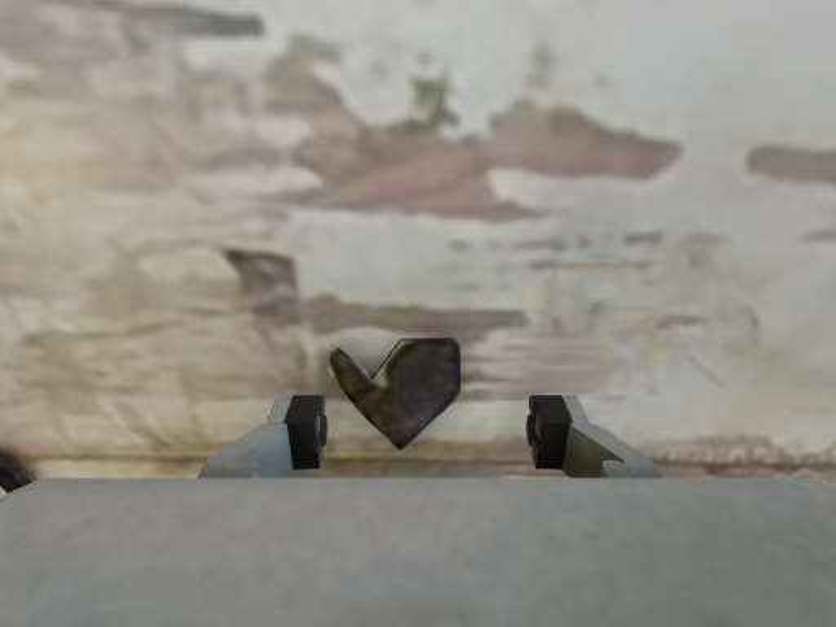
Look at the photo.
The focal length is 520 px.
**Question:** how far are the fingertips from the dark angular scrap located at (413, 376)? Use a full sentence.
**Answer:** The gap from the gripper tips to the dark angular scrap located at (413, 376) is around 2.1 cm.

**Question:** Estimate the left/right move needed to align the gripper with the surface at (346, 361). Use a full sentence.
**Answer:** The arm's lateral step to align the jaws with the surface at (346, 361) is 2.9 cm left.

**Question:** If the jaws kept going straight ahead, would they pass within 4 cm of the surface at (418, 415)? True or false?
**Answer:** True

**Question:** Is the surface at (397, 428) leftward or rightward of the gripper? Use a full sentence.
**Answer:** The surface at (397, 428) lies to the gripper's left.

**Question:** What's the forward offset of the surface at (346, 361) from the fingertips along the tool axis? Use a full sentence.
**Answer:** The forward distance from the fingertips along the gripper's pointing direction to the surface at (346, 361) is 1.9 cm.

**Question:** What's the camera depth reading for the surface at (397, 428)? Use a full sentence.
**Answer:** The surface at (397, 428) is at a depth of 20.3 cm.

